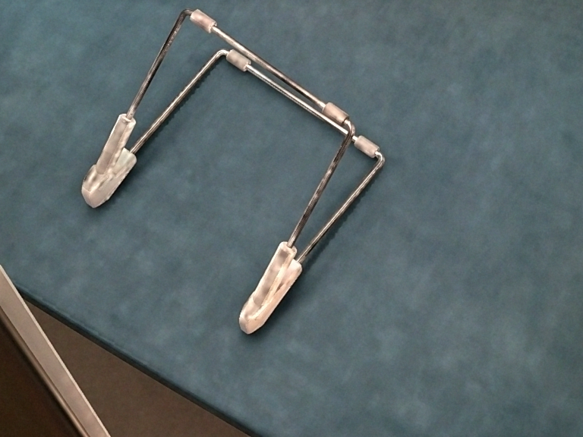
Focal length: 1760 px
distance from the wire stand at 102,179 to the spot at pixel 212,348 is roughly 0.14 metres
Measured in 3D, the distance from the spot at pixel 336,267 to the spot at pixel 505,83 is 0.18 metres.
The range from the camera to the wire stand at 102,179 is 1.19 metres.
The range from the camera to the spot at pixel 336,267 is 1.19 metres.
